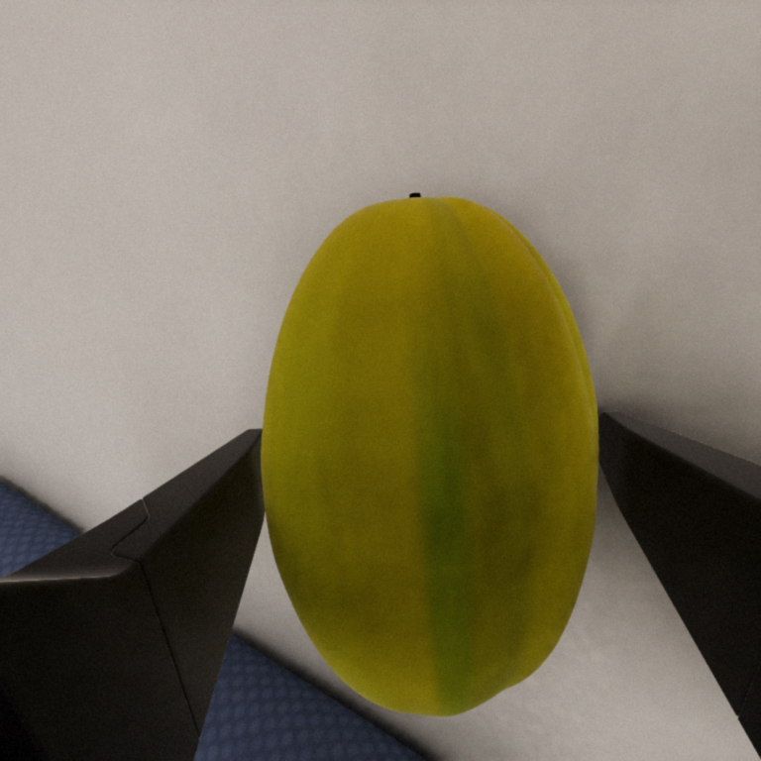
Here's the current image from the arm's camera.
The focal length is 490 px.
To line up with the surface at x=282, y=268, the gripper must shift left.
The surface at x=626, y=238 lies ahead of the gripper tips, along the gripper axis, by 0.010 meters.
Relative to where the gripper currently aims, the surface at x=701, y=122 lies 0.050 meters to the right and 0.066 meters up.
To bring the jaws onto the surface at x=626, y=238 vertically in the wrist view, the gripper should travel 0.044 meters up.
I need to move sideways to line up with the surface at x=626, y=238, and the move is 0.041 meters to the right.
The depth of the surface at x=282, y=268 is 0.150 meters.
